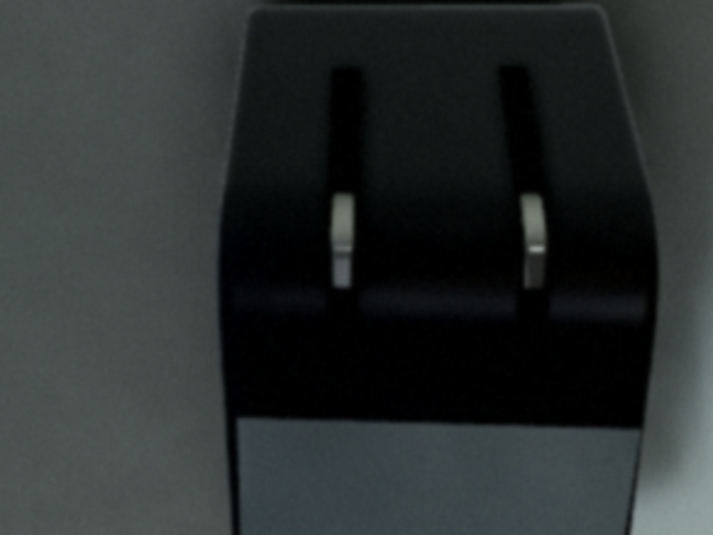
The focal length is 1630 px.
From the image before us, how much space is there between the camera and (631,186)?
11.1cm

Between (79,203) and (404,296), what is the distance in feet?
0.176

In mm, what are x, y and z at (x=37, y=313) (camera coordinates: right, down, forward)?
(-31, 5, 160)

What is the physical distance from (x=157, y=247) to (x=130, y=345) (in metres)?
0.012

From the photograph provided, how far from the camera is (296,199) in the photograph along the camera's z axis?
0.110 metres

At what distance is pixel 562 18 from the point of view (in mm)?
131

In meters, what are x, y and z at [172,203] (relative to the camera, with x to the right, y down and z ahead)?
(-0.017, -0.006, 0.153)

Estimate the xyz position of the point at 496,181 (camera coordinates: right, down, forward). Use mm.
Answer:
(10, -6, 111)

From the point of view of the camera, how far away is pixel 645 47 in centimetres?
14.3

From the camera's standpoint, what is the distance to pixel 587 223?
0.357 feet

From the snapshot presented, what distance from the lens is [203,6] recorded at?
141 millimetres

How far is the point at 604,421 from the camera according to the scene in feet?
0.373

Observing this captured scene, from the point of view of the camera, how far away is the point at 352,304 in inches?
4.27

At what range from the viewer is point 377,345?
11.0 cm
